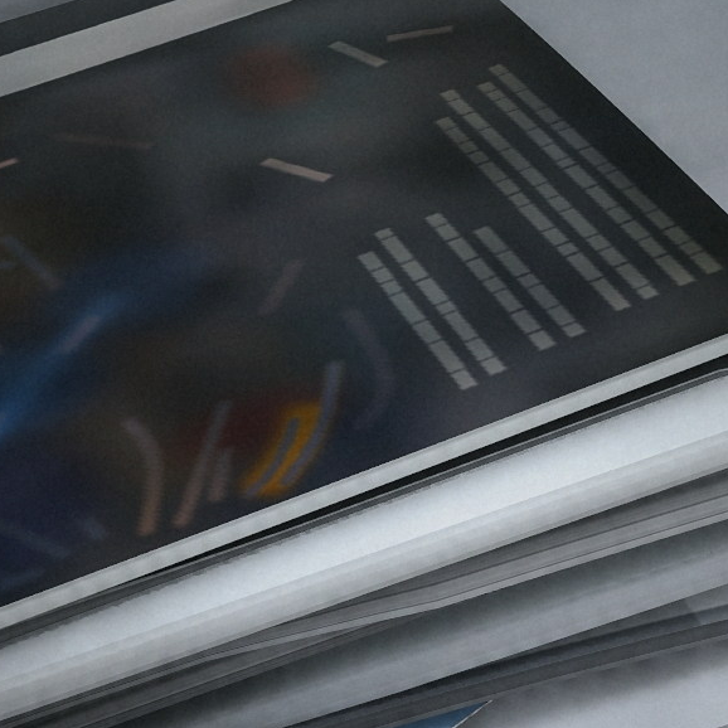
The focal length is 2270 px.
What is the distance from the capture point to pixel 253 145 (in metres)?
0.44

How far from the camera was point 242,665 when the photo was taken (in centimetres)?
34.9

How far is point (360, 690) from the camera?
1.182ft

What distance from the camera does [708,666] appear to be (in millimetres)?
383

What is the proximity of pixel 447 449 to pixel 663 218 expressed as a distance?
2.66 inches

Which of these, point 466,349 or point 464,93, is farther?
point 464,93

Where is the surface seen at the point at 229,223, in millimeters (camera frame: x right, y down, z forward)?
(-24, -26, 415)

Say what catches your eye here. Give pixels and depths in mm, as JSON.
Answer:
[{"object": "dark magazine", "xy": [149, 155], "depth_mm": 444}]

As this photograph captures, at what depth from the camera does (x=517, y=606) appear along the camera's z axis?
1.200 feet

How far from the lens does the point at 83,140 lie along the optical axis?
17.90 inches

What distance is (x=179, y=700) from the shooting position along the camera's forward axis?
1.144 ft

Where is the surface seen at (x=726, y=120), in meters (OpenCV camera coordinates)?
(0.096, -0.064, 0.601)

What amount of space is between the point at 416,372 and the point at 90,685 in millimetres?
73

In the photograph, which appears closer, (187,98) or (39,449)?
(39,449)

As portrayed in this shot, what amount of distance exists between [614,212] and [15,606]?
0.419 feet

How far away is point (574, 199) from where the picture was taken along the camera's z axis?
399 millimetres

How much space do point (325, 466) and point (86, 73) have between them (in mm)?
164
